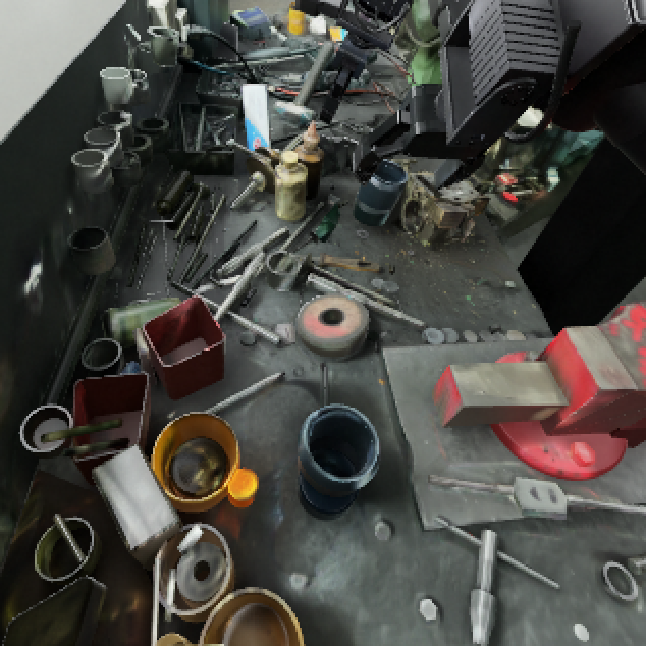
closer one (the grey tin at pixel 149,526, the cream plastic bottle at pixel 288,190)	The grey tin.
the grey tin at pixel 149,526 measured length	0.085 metres.
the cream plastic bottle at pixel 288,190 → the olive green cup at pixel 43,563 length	0.551 metres.
